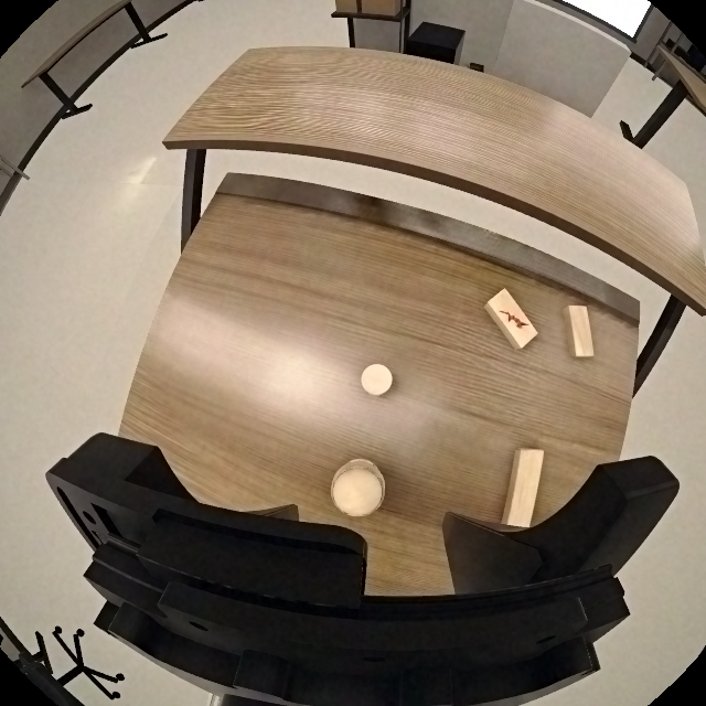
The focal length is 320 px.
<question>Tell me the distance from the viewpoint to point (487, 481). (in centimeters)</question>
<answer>~29.9 centimetres.</answer>
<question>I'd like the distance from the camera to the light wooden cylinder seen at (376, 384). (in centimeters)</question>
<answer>~29.5 centimetres.</answer>
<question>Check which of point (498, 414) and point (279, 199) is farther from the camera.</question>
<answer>Point (279, 199).</answer>
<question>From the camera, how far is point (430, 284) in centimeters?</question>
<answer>~34.0 centimetres.</answer>
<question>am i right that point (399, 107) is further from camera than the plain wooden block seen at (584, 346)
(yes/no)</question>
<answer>No.</answer>
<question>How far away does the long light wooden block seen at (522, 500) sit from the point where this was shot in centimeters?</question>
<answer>~27.9 centimetres.</answer>
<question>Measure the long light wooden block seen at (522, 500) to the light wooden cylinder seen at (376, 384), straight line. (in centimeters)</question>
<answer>~20.3 centimetres.</answer>
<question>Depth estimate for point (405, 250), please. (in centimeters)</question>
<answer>~34.9 centimetres.</answer>
